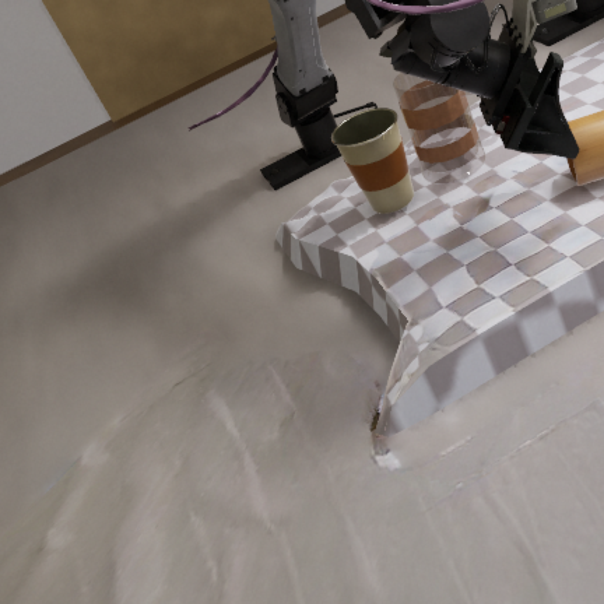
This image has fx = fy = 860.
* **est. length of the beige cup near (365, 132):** 0.13m
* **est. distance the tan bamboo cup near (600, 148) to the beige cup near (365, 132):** 0.30m
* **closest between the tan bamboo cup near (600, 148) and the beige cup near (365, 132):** the tan bamboo cup
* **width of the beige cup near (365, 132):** 0.07m
